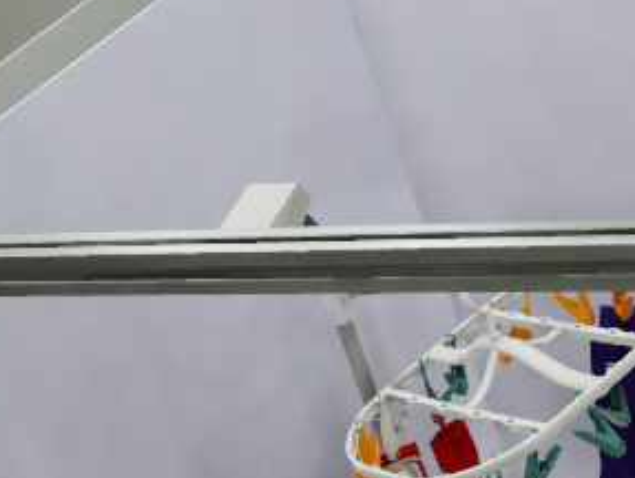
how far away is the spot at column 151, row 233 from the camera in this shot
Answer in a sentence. The estimated depth of the spot at column 151, row 233 from the camera is 2.14 m.
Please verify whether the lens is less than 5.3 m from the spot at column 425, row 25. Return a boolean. true
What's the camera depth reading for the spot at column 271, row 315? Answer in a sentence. The estimated depth of the spot at column 271, row 315 from the camera is 3.12 m.
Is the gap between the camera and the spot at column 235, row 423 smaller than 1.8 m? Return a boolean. false
